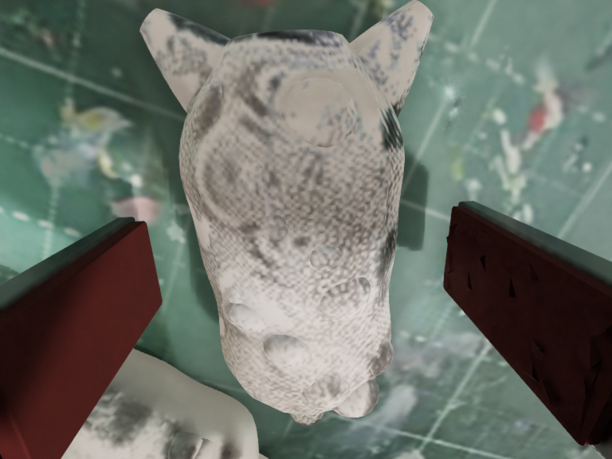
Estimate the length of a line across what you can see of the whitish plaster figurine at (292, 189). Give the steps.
Actual size ≈ 8.0 cm
Opposite edges: (287, 29), (300, 425)
Size in pixels = √((300 − 287)² + (425 − 29)²) = 396 px
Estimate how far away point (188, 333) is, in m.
0.100
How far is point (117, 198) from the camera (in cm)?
8.5
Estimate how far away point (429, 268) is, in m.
0.096
